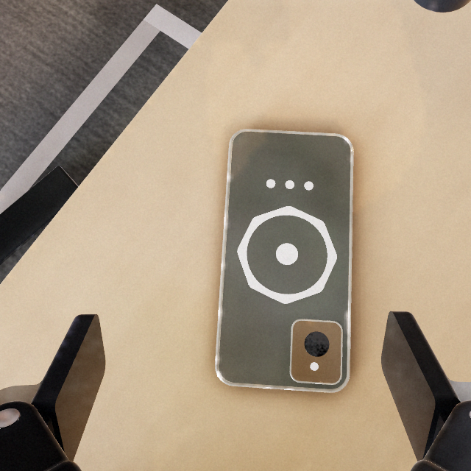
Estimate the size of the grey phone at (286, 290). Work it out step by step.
Physical size ~ 14.7 cm
Edge pixels: (281, 389), (295, 131)
Size in the image = sqrt((295 - 281)**2 + (389 - 131)**2) = 258 px
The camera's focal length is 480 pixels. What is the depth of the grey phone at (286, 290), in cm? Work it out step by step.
Depth = focal length * physical size / size in the image = 480 * 14.7 / 258 = 27.3 cm
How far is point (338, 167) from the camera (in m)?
0.283
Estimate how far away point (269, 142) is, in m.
0.287
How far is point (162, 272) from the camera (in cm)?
28.5
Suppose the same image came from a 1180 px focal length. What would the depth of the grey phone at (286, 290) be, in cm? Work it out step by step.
Depth = focal length * physical size / size in the image = 1180 * 14.7 / 258 = 67.2 cm
